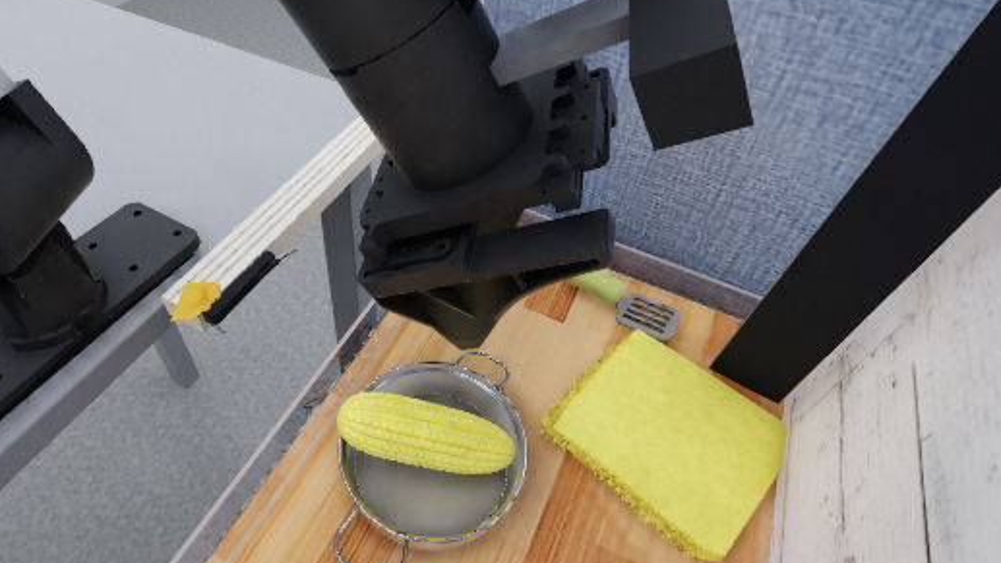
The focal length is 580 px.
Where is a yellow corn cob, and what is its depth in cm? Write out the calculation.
Location: (405, 426)
Opposite edges: (339, 413), (512, 456)
Apparent size = √((512 - 339)² + (456 - 413)²) = 178 px
Actual size ≈ 9.6 cm
Depth = focal length × actual size / apparent size = 580 × 9.6 / 178 = 31.3 cm
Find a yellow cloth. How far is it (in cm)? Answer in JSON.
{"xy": [728, 445], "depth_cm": 33.8}
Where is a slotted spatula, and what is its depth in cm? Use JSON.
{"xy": [606, 285], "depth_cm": 40.6}
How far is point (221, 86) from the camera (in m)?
0.58
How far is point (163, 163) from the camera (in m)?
0.50
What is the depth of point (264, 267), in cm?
41.6
